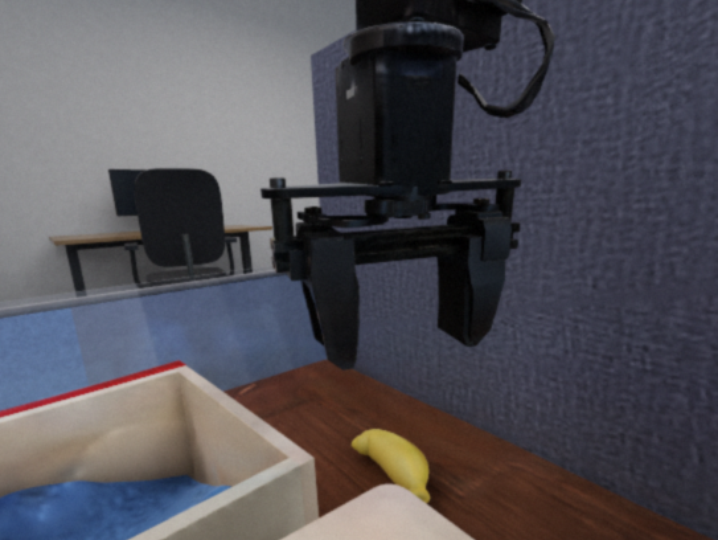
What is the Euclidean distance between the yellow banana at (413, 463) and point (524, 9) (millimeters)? ~207 mm
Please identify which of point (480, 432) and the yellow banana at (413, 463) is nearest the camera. The yellow banana at (413, 463)
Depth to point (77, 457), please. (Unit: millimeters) ~169 mm
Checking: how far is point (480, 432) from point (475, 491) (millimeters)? ~65 mm
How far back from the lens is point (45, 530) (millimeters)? ~148 mm
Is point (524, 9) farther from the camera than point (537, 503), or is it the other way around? Point (537, 503)
